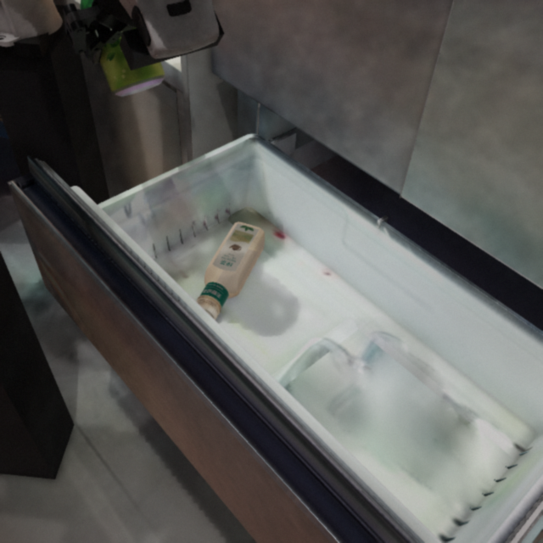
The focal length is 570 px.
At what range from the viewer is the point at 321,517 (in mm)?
539

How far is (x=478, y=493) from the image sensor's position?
75.7 cm

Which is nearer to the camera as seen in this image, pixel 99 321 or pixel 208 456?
pixel 208 456

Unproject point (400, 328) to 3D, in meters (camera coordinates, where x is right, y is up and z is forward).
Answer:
(0.209, -0.093, 0.930)

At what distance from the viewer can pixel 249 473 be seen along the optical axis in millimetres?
623

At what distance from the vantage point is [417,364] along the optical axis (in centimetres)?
88.5

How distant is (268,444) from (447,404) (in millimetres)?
363

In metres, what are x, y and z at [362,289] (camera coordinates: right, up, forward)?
(0.154, -0.031, 0.970)

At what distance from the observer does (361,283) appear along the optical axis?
3.174ft

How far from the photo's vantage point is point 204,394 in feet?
2.034

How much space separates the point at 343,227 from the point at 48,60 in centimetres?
65.6

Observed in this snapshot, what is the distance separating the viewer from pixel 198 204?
101.9cm

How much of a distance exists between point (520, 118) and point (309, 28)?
315mm

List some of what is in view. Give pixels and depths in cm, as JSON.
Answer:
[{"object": "drink bottle", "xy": [221, 266], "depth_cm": 93.1}]

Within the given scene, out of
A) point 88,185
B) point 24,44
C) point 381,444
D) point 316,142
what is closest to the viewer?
point 381,444

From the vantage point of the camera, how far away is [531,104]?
583mm

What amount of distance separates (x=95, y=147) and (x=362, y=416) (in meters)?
0.942

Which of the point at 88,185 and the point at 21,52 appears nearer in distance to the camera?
the point at 21,52
